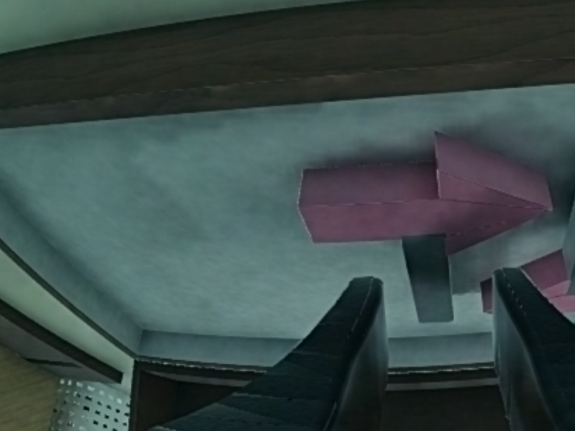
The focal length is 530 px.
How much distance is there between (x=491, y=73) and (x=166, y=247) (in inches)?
4.24

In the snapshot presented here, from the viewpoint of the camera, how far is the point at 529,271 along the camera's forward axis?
13.0 centimetres

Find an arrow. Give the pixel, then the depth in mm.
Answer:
[409, 212], 101 mm

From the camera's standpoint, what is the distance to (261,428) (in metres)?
0.065

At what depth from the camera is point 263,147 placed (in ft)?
0.349

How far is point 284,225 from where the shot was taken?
130mm

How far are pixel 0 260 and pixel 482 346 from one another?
7.74 inches

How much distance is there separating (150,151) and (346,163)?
0.043m

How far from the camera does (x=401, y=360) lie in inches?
7.01

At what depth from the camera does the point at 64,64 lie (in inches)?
3.75

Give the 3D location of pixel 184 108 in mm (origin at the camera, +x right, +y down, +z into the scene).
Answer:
(-17, -17, 83)

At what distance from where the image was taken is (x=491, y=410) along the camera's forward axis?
19.3 centimetres

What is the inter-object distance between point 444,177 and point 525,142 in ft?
0.065

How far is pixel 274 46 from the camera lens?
0.264 ft

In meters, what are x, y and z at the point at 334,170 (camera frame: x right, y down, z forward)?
(0.010, -0.009, 0.107)

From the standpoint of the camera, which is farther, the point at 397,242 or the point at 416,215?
the point at 397,242
